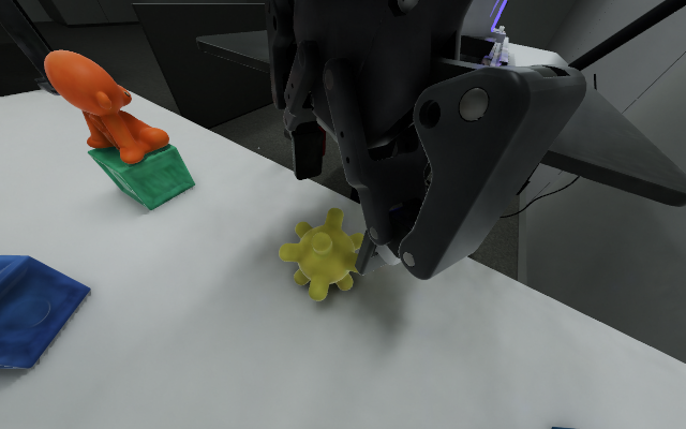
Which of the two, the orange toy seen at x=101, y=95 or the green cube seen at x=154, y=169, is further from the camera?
The green cube
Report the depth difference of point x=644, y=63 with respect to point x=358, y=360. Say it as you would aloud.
Seventy-four centimetres
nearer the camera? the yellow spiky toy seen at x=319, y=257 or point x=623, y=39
The yellow spiky toy seen at x=319, y=257
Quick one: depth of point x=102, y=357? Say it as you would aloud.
Fifteen centimetres
